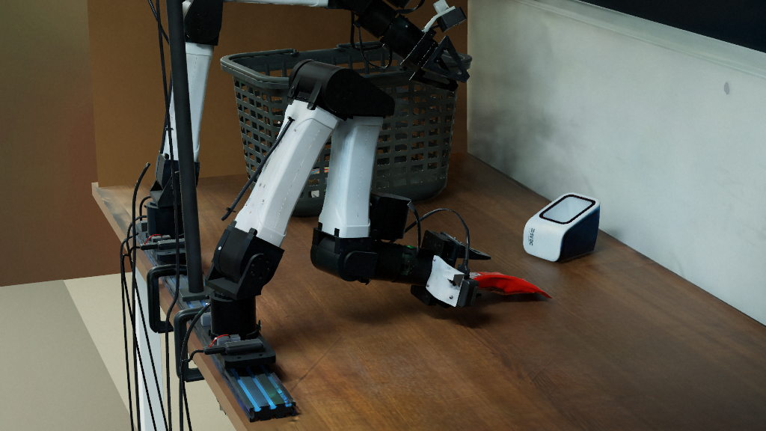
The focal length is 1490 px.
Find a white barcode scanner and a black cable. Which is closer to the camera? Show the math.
White barcode scanner: pixel (580, 215), depth ≈ 249.7 cm
Black cable: pixel (173, 173), depth ≈ 224.8 cm
Comparison: 224.8 < 249.7
Answer: black cable
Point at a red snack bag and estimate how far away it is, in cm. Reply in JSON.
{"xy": [491, 280], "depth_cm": 226.2}
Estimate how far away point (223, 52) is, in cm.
302.2
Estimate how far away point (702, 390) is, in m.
1.961
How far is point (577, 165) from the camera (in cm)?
274.6
